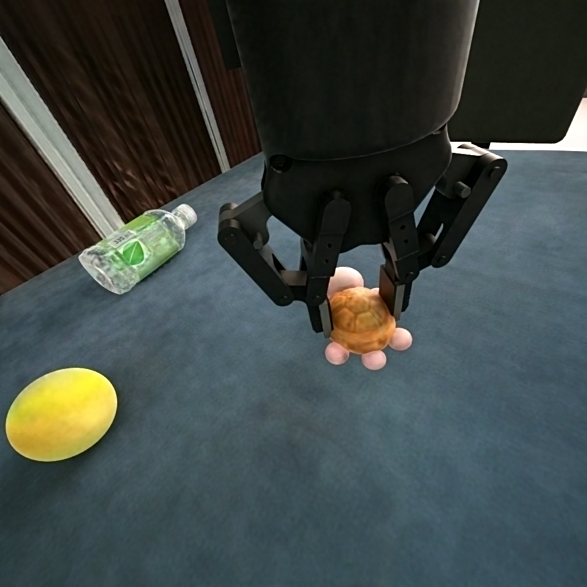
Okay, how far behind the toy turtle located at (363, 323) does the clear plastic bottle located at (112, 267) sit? Something like 5.9 in.
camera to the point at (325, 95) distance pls Roughly 3.0 in.
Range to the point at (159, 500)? Around 7.2 in.
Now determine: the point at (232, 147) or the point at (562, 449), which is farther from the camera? The point at (232, 147), I'd say.
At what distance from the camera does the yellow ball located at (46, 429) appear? About 7.0 in from the camera.
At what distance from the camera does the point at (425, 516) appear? Close to 6.0 in.
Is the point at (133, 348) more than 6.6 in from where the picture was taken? Yes.
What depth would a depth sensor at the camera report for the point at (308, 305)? Looks like 6.7 in.
